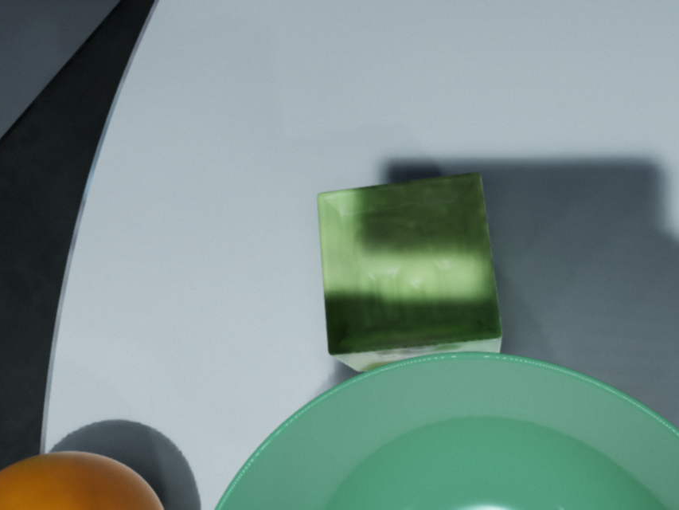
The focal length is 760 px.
How far does the camera sit from the light green block at pixel (393, 301) in inches? No need to be exact.

~9 inches

distance from camera to pixel (673, 24) in inches? No need to be exact.

~12 inches

What's the 3D distance the light green block at pixel (393, 301) to pixel (673, 24) in inches? No need to be exact.

~7 inches

What's the depth to pixel (140, 241) in inches? No need to be exact.

~12 inches

Who is nearer to the camera, pixel (481, 111) or pixel (27, 143)?

pixel (481, 111)

